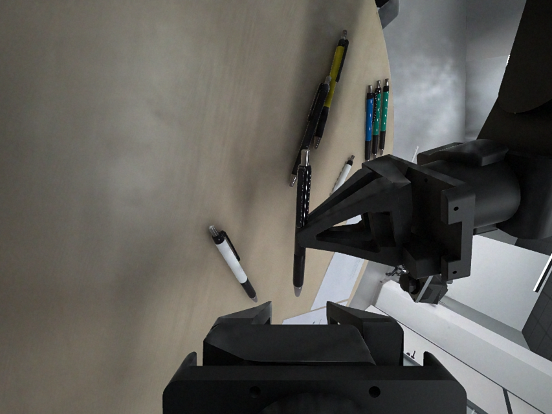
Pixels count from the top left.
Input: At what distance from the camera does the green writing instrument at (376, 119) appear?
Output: The green writing instrument at (376, 119) has a depth from the camera of 34.9 cm.
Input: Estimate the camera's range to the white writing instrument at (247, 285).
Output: From the lens, the white writing instrument at (247, 285) is about 24.8 cm away.
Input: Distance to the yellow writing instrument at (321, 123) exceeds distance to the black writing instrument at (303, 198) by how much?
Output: The difference in camera distance, the yellow writing instrument at (321, 123) minus the black writing instrument at (303, 198), is 10.3 cm.
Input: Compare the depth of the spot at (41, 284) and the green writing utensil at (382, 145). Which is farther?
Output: Of the spot at (41, 284) and the green writing utensil at (382, 145), the camera is farther from the green writing utensil at (382, 145).
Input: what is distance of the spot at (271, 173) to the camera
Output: The spot at (271, 173) sits 23.4 cm from the camera.
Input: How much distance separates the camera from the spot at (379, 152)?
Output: In camera coordinates, the spot at (379, 152) has a depth of 41.8 cm.
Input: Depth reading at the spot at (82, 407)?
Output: The depth of the spot at (82, 407) is 17.6 cm.
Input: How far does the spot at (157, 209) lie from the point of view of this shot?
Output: The spot at (157, 209) is at a depth of 16.7 cm.
